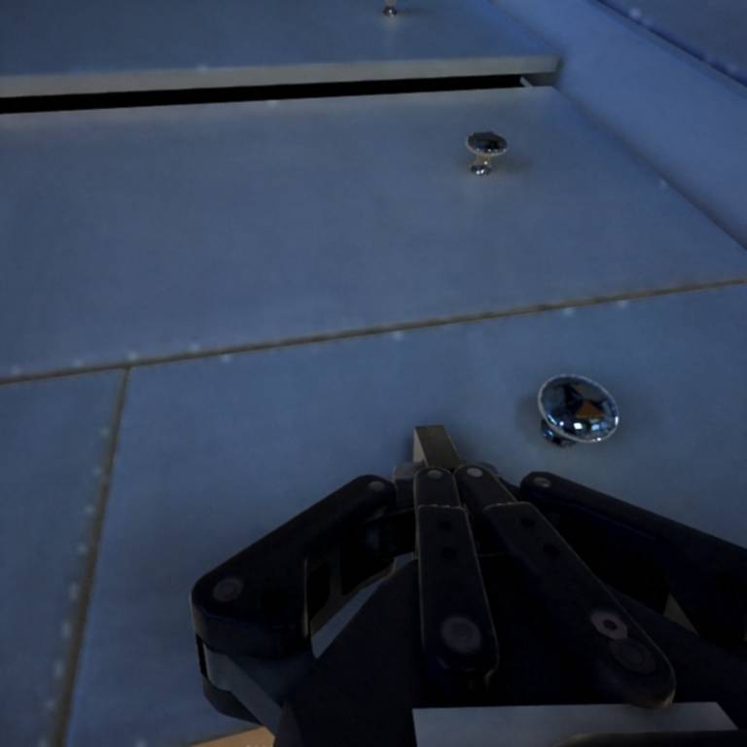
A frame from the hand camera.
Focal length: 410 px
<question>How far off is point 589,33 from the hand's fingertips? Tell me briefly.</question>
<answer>446 mm in a straight line.</answer>
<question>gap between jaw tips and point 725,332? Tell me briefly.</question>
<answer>roughly 185 mm</answer>
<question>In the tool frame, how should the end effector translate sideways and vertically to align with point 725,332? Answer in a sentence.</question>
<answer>In the end effector's frame, pointing the fingers straight at point 725,332 calls for a shift of 172 mm right and 36 mm up.</answer>
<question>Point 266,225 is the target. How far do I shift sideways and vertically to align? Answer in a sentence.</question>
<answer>The offset is 88 mm left and 95 mm up.</answer>
